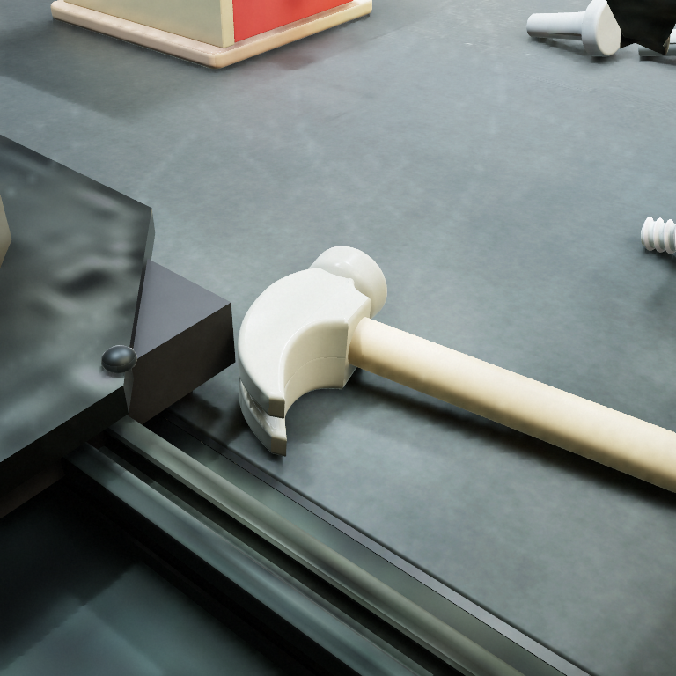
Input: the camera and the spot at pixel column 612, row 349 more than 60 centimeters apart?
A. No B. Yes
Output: A
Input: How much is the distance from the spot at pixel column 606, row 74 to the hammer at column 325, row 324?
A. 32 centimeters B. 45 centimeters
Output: A
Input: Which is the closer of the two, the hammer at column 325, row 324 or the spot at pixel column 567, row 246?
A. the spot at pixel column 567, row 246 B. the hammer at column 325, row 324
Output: B
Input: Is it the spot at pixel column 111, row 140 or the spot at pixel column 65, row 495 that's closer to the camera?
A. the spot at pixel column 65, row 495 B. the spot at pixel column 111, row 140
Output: A
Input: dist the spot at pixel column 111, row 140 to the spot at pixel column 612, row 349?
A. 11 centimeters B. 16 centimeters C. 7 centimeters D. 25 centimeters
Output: D
